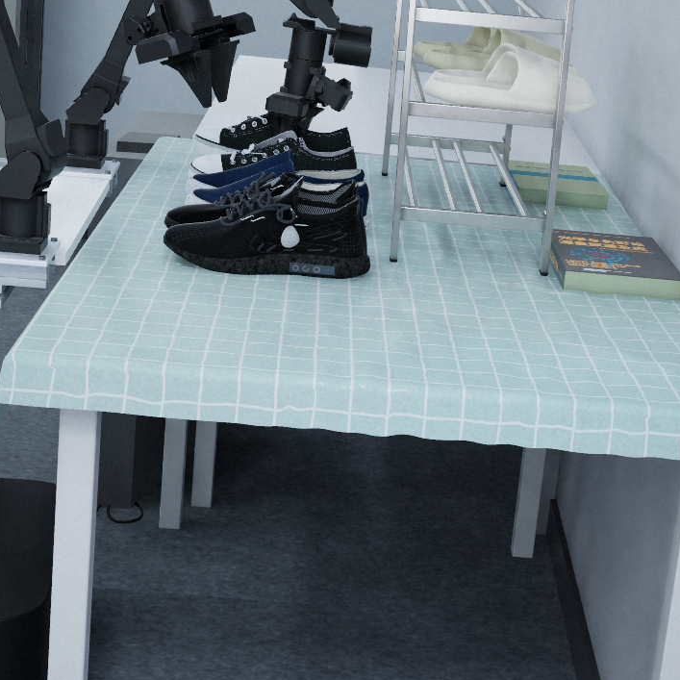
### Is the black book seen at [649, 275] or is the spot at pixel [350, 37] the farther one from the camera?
The more distant is the spot at pixel [350, 37].

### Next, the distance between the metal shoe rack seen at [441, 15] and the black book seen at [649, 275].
Straight line: 1.4 feet.

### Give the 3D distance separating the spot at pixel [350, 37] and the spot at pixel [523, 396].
I'd say 3.6 feet.

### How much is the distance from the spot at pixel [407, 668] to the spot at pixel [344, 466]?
About 3.0 feet apart.

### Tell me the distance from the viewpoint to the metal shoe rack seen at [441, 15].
Its depth is about 7.1 feet.

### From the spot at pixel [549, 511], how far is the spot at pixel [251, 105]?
Roughly 3.5 feet in a straight line.

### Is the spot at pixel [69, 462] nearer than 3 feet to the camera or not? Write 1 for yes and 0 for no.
0

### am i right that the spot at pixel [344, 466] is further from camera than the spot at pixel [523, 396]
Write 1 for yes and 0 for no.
1

